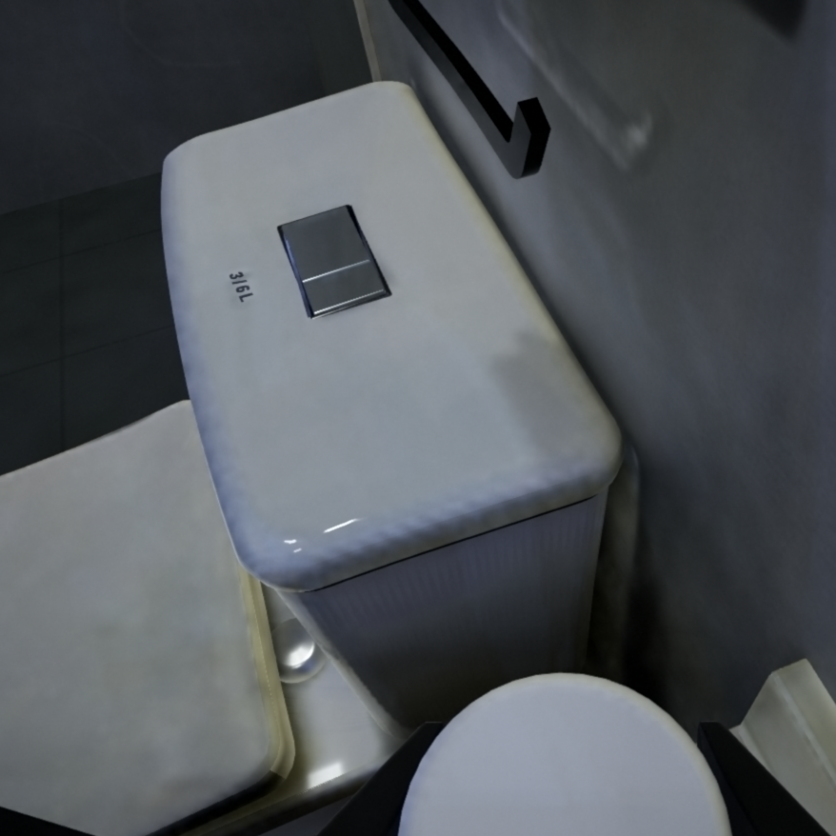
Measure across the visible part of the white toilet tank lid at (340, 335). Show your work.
Real span: about 18.2 cm
Opposite edges: (187, 387), (525, 273)
Span in pixels = sqrt((525 - 187)^2 + (387 - 273)^2) = 357 px
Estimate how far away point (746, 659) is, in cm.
28.7
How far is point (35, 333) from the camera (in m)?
1.353
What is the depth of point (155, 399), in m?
1.240
